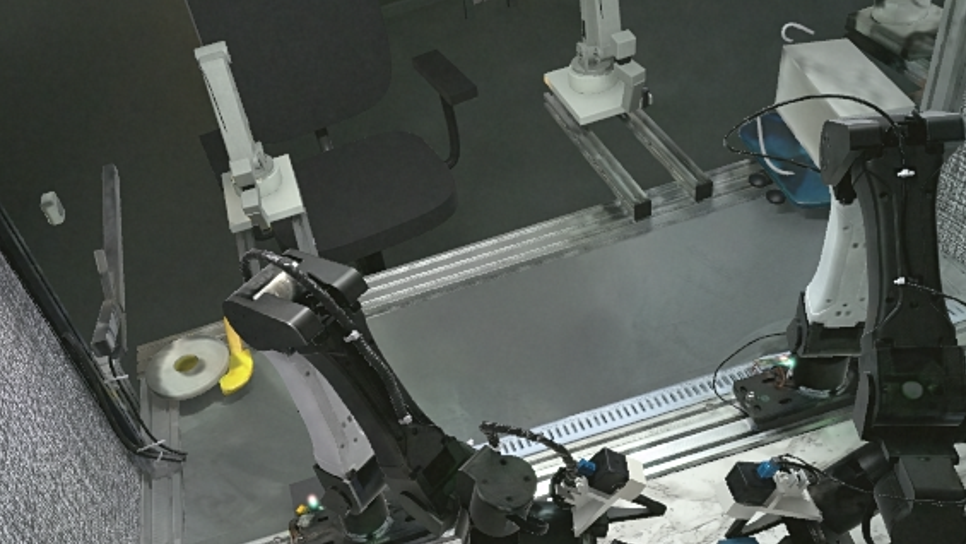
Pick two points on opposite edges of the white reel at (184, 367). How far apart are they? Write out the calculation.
True size ≈ 13.9 cm
Endpoints: (148, 386), (227, 347)
Size in pixels = √((227 - 148)² + (386 - 347)²) = 88 px
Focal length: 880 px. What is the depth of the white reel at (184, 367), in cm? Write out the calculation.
Depth = focal length · true size / size in pixels = 880 · 13.9 / 88 = 139.0 cm
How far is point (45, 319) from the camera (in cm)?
110.1
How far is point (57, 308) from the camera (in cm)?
109.7
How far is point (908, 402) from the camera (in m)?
0.74
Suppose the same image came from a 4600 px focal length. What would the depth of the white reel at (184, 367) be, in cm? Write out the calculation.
Depth = focal length · true size / size in pixels = 4600 · 13.9 / 88 = 726.6 cm
